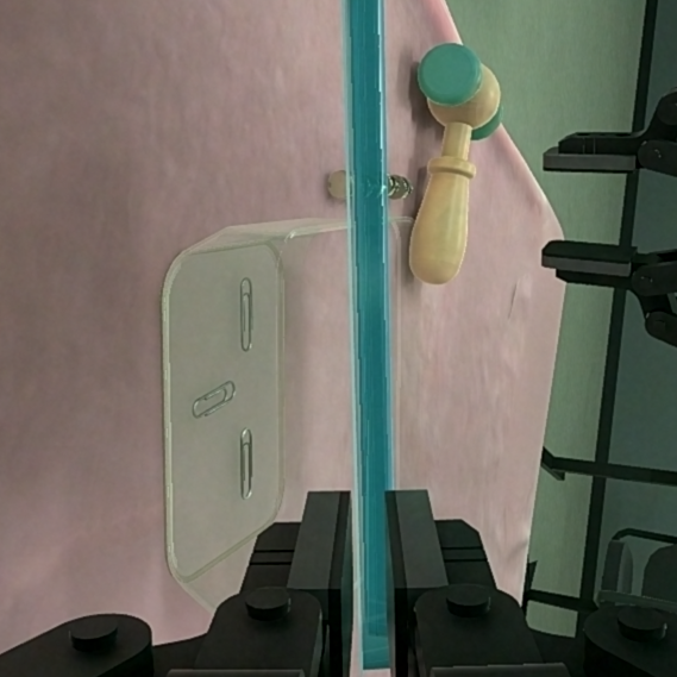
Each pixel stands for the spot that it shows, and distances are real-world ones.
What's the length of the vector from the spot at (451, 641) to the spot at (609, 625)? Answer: 18 mm
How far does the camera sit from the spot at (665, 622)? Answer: It's roughly 105 mm from the lens.
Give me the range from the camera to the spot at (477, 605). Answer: I'd say 108 mm.
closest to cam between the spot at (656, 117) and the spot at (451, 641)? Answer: The spot at (451, 641).
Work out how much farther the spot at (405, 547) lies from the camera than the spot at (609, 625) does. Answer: By about 24 mm.
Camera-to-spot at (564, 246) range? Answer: I'd estimate 412 mm.
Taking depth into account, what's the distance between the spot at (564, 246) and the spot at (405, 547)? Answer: It's about 303 mm.
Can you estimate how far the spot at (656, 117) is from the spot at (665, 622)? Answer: It comes to 302 mm.
